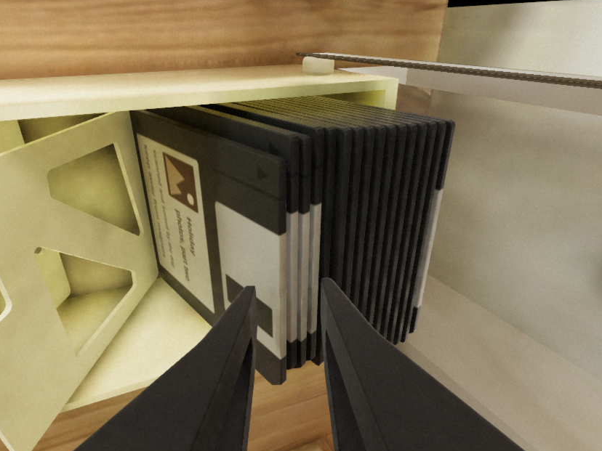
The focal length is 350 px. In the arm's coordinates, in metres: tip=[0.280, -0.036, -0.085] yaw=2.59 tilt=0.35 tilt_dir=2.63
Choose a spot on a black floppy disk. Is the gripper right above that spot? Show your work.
Black floppy disk: at (379, 301)
Spot straight below the gripper: (284, 290)
Gap right in the picture ~ 0.035 m
Gap up in the picture ~ -0.015 m
Picture right, in the arm's axes = (cos(yaw), sin(yaw)) = (cos(2.59), sin(2.59)) = (-0.852, 0.524)
Picture up, in the arm's axes = (-sin(yaw), cos(yaw)) = (-0.524, -0.852)
Move = gap right * picture right + gap up * picture up = 0.035 * (-0.852, 0.524) + (-0.015) * (-0.524, -0.852) = (-0.022, 0.031) m
Target = tip + move = (0.280, -0.036) + (-0.022, 0.031) = (0.258, -0.005) m
Length of the move = sqrt((-0.022)**2 + 0.031**2) = 0.038 m
Lined up (within 0.02 m)? 0.038 >= 0.02, so no
